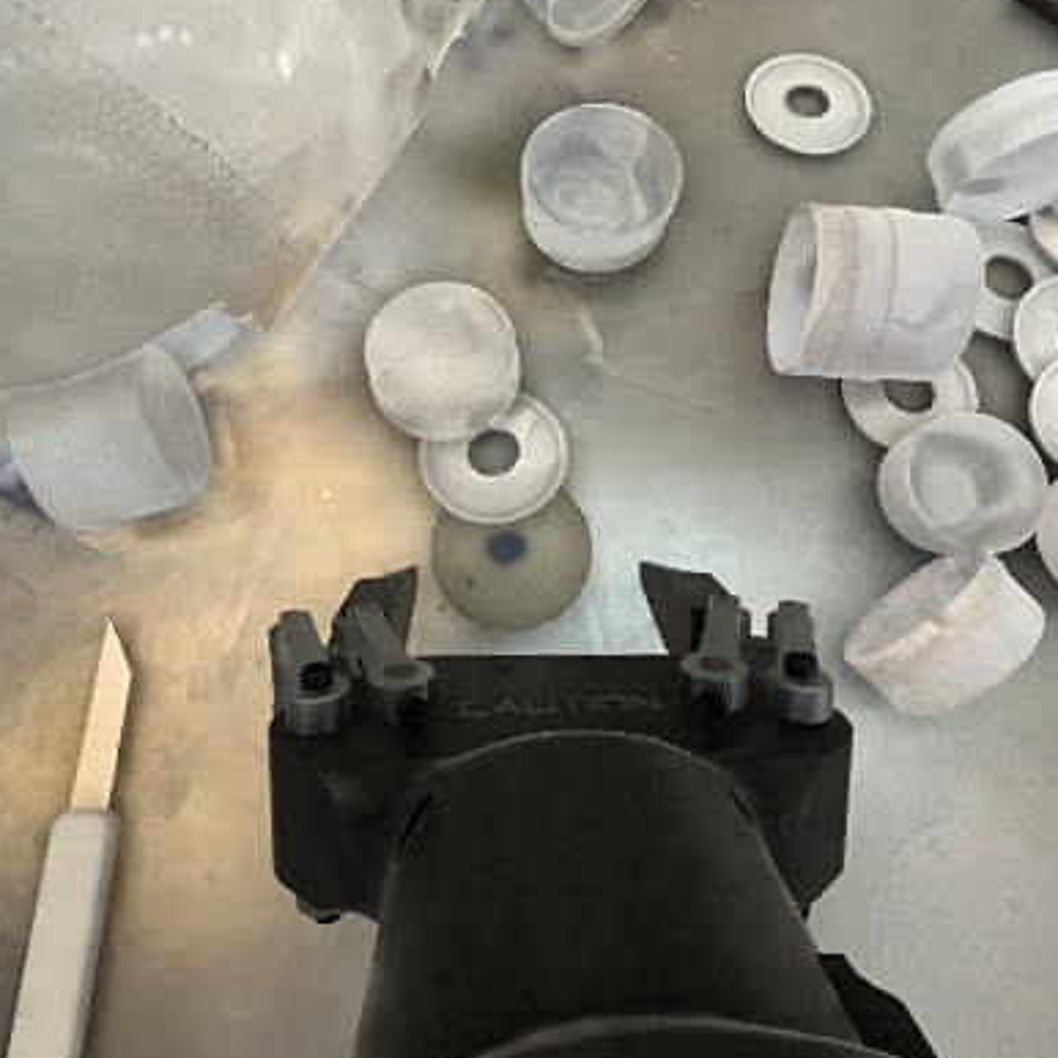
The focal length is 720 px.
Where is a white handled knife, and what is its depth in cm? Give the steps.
Location: (75, 905)
Endpoints: (38, 892), (106, 906)
Size in the image = √((106 - 38)² + (906 - 892)²) = 69 px
True size ≈ 2.0 cm
Distance from the camera = focal length · true size / size in the image = 720 · 2.0 / 69 = 20.9 cm
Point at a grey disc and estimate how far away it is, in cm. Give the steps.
Location: (555, 541)
Endpoints: (436, 580), (592, 551)
Size in the image = √((592 - 436)² + (580 - 551)²) = 159 px
True size ≈ 5.5 cm
Distance from the camera = focal length · true size / size in the image = 720 · 5.5 / 159 = 24.9 cm
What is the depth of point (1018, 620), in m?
0.200
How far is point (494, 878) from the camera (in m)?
0.066
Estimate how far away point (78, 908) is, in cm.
21.2
